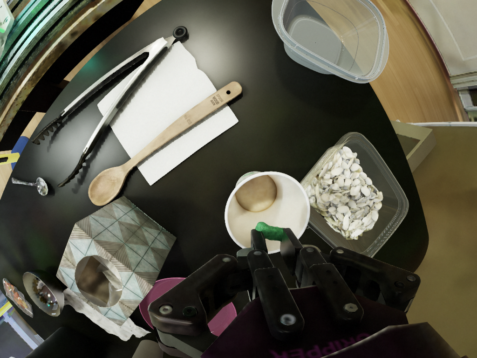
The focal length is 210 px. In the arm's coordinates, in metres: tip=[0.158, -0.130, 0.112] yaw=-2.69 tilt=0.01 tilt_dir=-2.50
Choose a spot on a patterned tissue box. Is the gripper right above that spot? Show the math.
Patterned tissue box: at (122, 242)
Going straight down, the gripper lands at: (249, 194)
Gap right in the image ~ -0.158 m
Gap up in the image ~ -0.037 m
Image right, in the arm's axes = (cos(yaw), sin(yaw)) = (cos(-2.69), sin(-2.69)) = (-0.900, -0.436)
Image up, in the arm's axes = (-sin(yaw), cos(yaw)) = (0.436, -0.900)
Move = gap right * image right + gap up * image up = -0.158 * (-0.900, -0.436) + (-0.037) * (0.436, -0.900) = (0.126, 0.102) m
Goal = tip + move = (0.158, -0.130) + (0.126, 0.102) = (0.284, -0.028) m
Length of the move = sqrt(0.126**2 + 0.102**2) = 0.162 m
Lined up (within 0.02 m)? 0.162 >= 0.02, so no
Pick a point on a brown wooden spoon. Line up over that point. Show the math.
Brown wooden spoon: at (104, 189)
Going straight down, the gripper lands at: (249, 194)
Gap right in the image ~ -0.236 m
Gap up in the image ~ 0.006 m
Image right, in the arm's axes = (cos(yaw), sin(yaw)) = (cos(-2.69), sin(-2.69)) = (-0.900, -0.436)
Image up, in the arm's axes = (-sin(yaw), cos(yaw)) = (0.436, -0.900)
Move = gap right * image right + gap up * image up = -0.236 * (-0.900, -0.436) + 0.006 * (0.436, -0.900) = (0.215, 0.097) m
Goal = tip + move = (0.158, -0.130) + (0.215, 0.097) = (0.373, -0.033) m
Length of the move = sqrt(0.215**2 + 0.097**2) = 0.236 m
Already lined up (within 0.02 m)? 0.236 >= 0.02, so no
